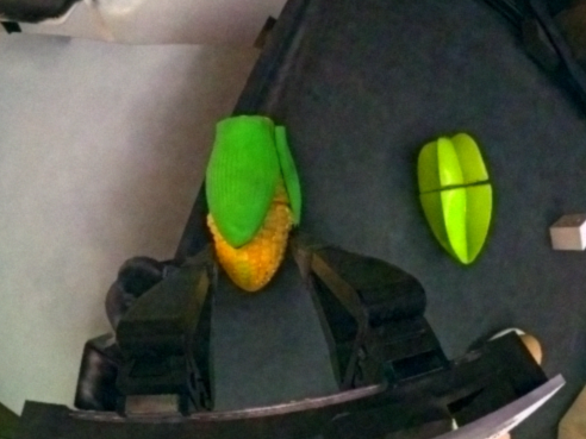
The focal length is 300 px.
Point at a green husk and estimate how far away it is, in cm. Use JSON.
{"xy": [254, 174], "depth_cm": 12.2}
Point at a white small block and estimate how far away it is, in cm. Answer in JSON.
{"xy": [566, 233], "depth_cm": 16.3}
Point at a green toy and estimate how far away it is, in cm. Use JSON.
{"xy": [440, 155], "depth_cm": 14.1}
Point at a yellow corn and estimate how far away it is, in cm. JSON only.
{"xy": [269, 251], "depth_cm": 13.2}
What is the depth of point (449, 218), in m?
0.144
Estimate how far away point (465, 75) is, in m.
0.179
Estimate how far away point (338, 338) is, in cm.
10.7
